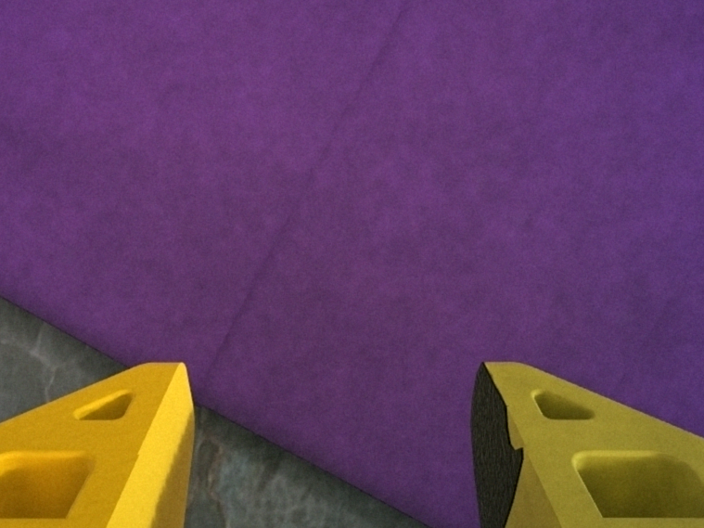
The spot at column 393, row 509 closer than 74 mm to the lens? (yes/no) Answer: No.
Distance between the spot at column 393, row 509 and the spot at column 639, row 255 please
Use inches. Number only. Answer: 2.9
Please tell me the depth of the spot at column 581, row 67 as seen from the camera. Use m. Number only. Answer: 0.157
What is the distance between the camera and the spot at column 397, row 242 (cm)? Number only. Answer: 16.4
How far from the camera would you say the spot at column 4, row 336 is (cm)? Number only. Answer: 17.7
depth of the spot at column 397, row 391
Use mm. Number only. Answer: 169
